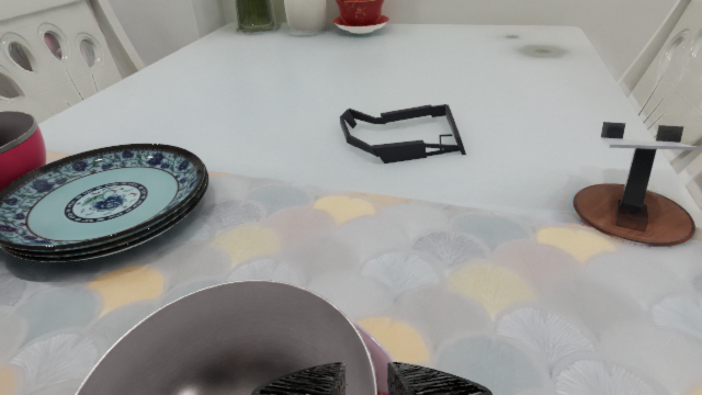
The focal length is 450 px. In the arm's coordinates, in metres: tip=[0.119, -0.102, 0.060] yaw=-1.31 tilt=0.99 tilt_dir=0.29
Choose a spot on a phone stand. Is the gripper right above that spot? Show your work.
Phone stand: at (675, 225)
Going straight down, the gripper lands at: (367, 392)
Error right in the image ≈ 0.261 m
Error up in the image ≈ 0.182 m
Image right, in the arm's axes = (cos(yaw), sin(yaw)) = (cos(-1.31), sin(-1.31)) = (0.258, -0.966)
Image up, in the arm's axes = (-sin(yaw), cos(yaw)) = (0.966, 0.258)
Move = error right * image right + error up * image up = 0.261 * (0.258, -0.966) + 0.182 * (0.966, 0.258) = (0.243, -0.205) m
Target = tip + move = (0.119, -0.102) + (0.243, -0.205) = (0.362, -0.307) m
Distance to move = sqrt(0.243^2 + (-0.205)^2) = 0.318 m
Lined up (within 0.02 m)? 0.318 >= 0.02, so no
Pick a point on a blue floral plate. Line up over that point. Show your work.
Blue floral plate: at (54, 192)
Going straight down, the gripper lands at: (367, 392)
Error right in the image ≈ -0.291 m
Error up in the image ≈ 0.242 m
Image right, in the arm's axes = (cos(yaw), sin(yaw)) = (cos(-1.31), sin(-1.31)) = (0.258, -0.966)
Image up, in the arm's axes = (-sin(yaw), cos(yaw)) = (0.966, 0.258)
Move = error right * image right + error up * image up = -0.291 * (0.258, -0.966) + 0.242 * (0.966, 0.258) = (0.159, 0.344) m
Target = tip + move = (0.119, -0.102) + (0.159, 0.344) = (0.278, 0.242) m
Distance to move = sqrt(0.159^2 + 0.344^2) = 0.379 m
Lined up to begin with (within 0.02 m)? 0.379 >= 0.02, so no
